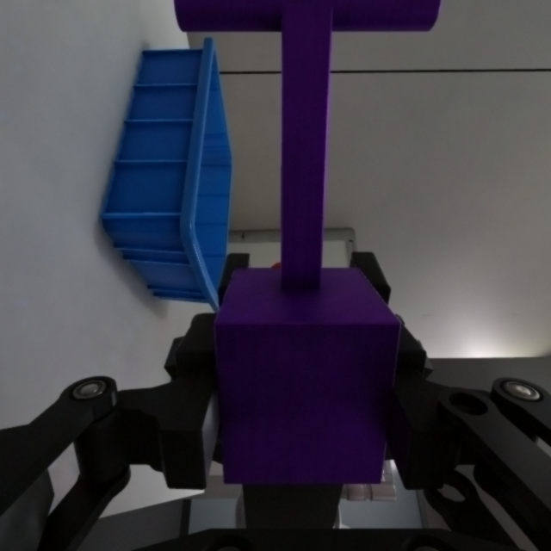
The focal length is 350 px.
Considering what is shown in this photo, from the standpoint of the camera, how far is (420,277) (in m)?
1.219

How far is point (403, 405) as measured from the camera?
54 millimetres

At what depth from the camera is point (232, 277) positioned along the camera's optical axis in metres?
0.076

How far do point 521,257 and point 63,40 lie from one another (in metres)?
1.291

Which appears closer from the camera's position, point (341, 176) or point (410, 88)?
point (410, 88)

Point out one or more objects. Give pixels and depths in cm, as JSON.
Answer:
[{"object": "purple block", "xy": [303, 354], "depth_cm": 5.7}, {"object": "blue box", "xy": [164, 222], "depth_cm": 25.9}]

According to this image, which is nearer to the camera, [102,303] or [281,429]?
[281,429]

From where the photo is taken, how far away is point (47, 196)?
7.94 inches

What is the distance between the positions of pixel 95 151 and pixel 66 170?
43mm

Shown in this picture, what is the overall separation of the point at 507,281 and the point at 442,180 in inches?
26.43

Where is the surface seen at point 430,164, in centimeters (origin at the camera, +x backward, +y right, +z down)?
(-77.5, 34.7, -24.8)

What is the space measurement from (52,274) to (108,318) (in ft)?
0.256

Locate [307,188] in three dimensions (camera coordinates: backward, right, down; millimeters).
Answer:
(-63, 6, -16)

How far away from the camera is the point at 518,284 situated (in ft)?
4.167

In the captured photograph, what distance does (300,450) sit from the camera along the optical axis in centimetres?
6.3

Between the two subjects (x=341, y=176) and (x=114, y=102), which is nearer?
(x=114, y=102)

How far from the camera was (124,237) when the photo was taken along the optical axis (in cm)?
27.2

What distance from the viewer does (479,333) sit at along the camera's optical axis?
1.712m
